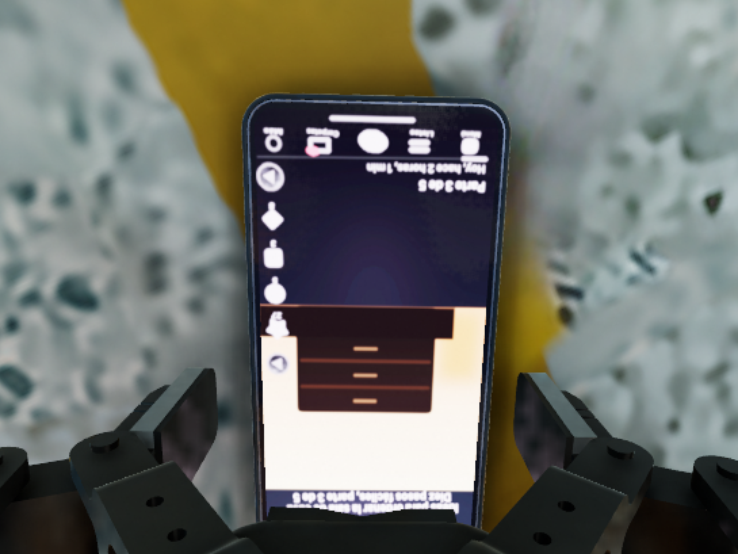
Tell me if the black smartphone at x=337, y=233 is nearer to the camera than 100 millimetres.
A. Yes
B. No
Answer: B
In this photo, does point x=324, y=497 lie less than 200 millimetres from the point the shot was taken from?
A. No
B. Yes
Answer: B
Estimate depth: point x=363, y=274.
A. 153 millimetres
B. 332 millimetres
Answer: A
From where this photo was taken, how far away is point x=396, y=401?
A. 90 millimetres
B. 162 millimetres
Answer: B
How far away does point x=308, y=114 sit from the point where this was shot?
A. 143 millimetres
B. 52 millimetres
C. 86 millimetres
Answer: A
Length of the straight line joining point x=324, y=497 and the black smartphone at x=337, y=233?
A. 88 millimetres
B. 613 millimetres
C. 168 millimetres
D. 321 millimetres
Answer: A
